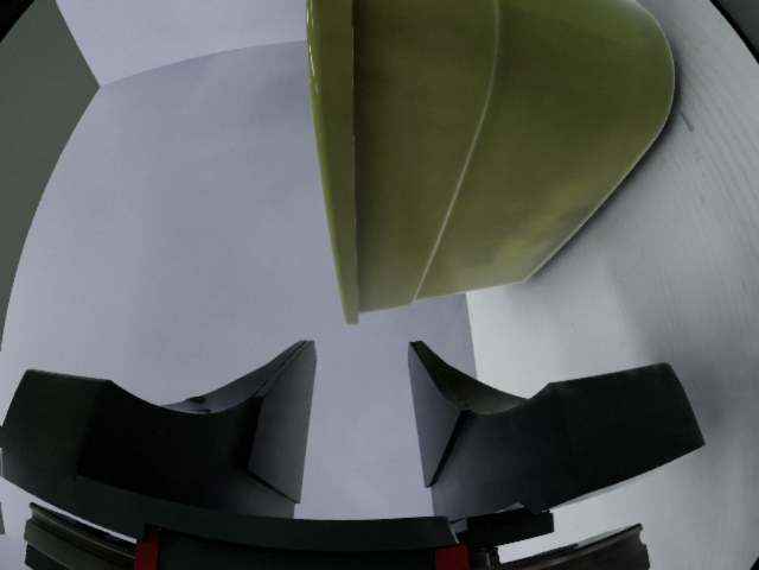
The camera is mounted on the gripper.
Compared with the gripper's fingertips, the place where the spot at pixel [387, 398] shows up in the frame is lower.
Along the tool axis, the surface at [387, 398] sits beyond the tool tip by 11 cm.
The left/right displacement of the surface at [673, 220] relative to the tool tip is 15 cm to the right.
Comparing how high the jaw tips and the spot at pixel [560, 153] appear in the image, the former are lower.
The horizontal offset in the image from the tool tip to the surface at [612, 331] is 15 cm to the right.
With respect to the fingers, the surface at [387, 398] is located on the right.
